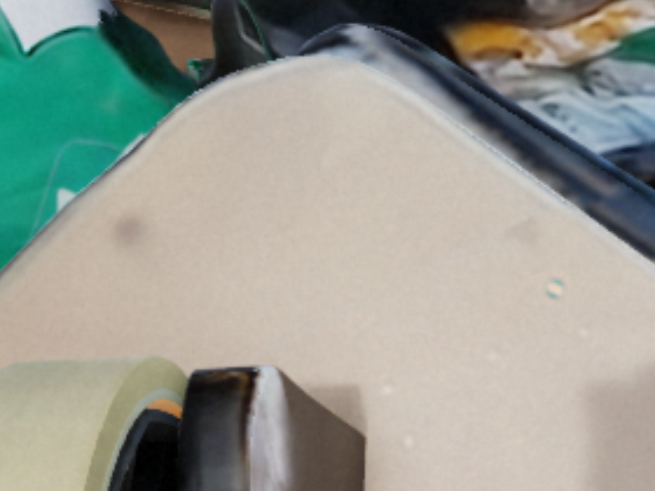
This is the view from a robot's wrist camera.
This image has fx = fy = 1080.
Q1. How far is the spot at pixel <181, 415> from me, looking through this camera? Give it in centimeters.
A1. 19.2

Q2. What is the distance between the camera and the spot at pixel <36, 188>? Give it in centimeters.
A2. 63.5

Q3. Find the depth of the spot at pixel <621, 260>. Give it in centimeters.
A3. 26.3

